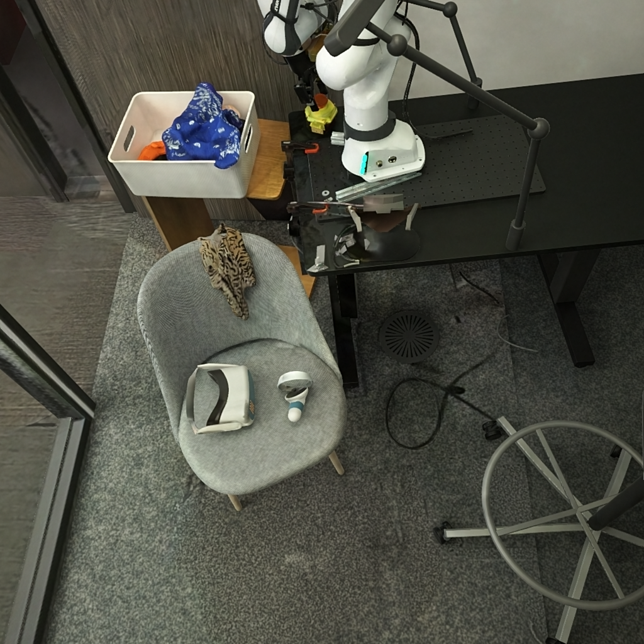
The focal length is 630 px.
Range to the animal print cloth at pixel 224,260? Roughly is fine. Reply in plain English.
I'd estimate 1.6 m.
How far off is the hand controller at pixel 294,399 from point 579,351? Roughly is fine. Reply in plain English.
Best guess: 1.1 m.
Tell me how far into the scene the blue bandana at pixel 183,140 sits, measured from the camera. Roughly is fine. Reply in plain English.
It's 1.8 m away.
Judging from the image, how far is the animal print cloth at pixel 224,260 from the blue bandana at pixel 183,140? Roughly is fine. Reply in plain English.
approx 0.4 m
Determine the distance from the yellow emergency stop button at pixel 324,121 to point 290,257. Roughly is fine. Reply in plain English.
I'd say 0.8 m.
